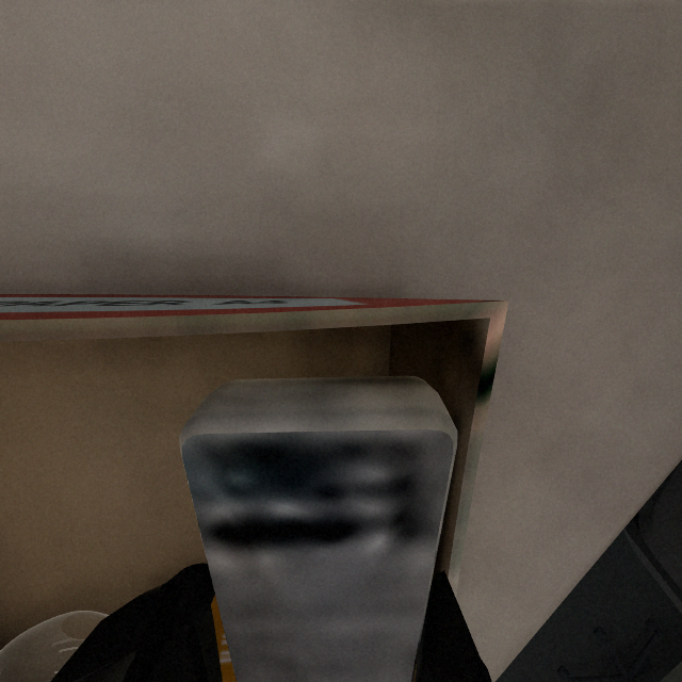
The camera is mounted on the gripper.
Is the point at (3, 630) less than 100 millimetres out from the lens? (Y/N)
N.
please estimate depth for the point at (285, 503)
63 millimetres.
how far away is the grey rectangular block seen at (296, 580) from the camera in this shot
71 millimetres.
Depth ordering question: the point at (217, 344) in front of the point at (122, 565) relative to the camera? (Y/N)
Y.
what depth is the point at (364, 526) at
65 millimetres.
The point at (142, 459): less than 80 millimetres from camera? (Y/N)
N.
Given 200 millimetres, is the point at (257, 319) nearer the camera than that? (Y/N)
Y.
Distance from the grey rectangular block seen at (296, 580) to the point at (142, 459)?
106 millimetres.
